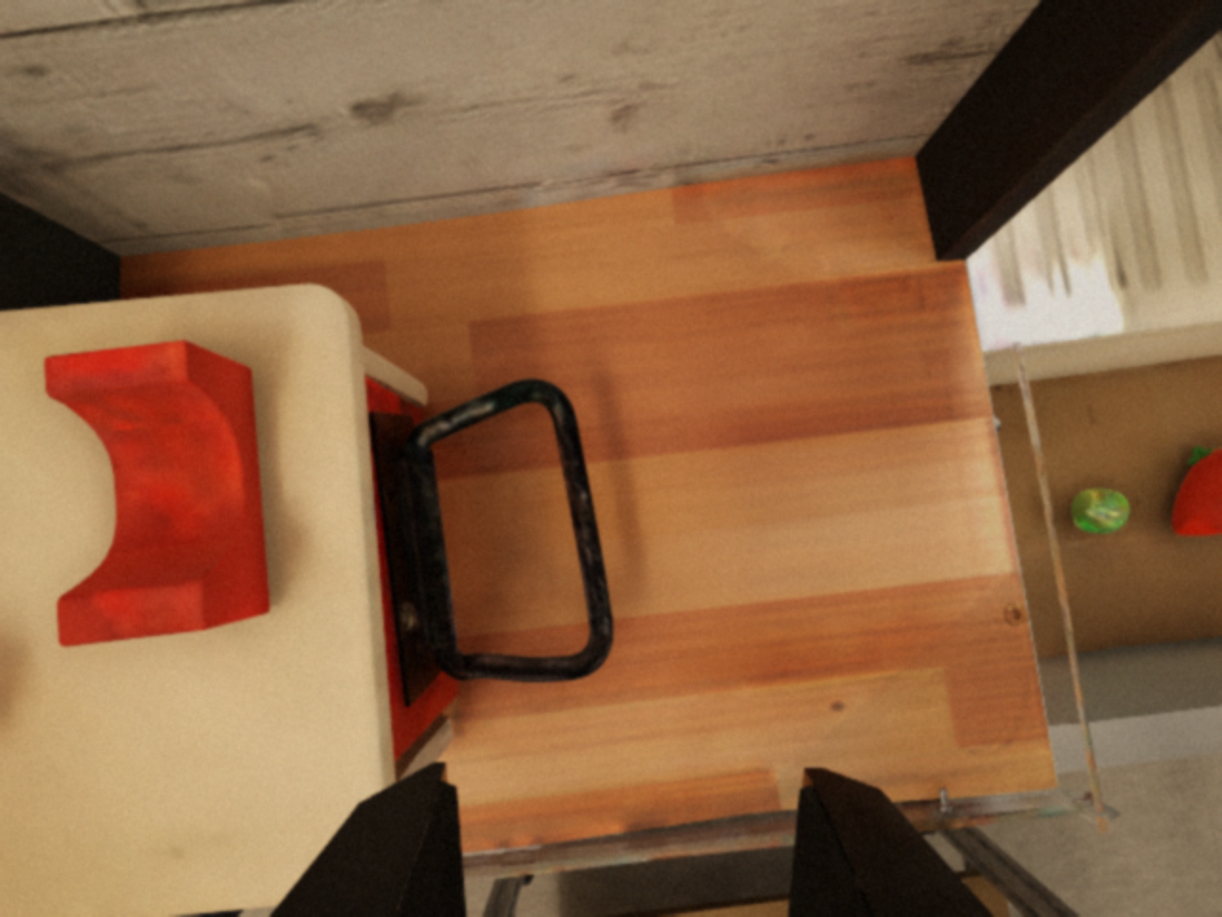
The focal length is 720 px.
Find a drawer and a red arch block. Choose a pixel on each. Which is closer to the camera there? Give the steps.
Drawer: pixel (417, 614), depth ≈ 22.6 cm
Red arch block: pixel (170, 423), depth ≈ 16.2 cm
Depths: 16.2 < 22.6
Closer: red arch block
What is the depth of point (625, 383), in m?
0.28
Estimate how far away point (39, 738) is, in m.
0.17
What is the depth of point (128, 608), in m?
0.14
